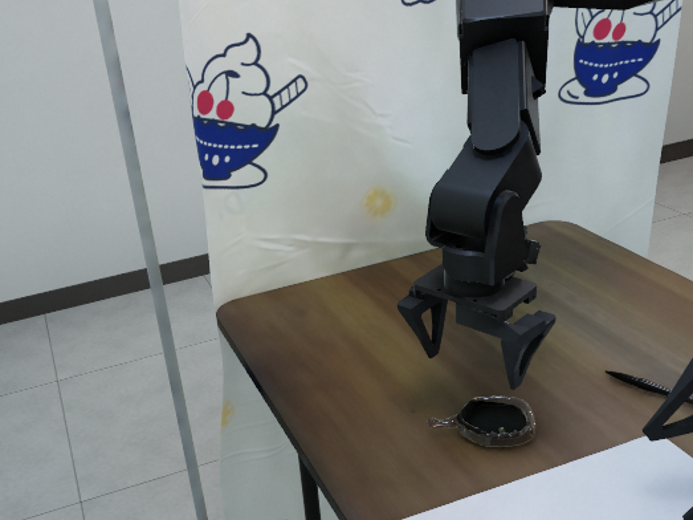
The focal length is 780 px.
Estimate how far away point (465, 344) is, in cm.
96.5
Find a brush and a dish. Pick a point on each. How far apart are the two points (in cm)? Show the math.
Brush: pixel (644, 385), depth ≈ 83.8 cm
Dish: pixel (508, 413), depth ≈ 81.6 cm
Difference in the image plane ≈ 15.6 cm
Depth difference = 83.8 − 81.6 = 2.2 cm
Total distance = √(difference in the image plane² + depth difference²) = √(15.6² + 2.2²) = 15.8 cm
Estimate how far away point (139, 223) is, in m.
1.12
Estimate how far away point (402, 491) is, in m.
0.75
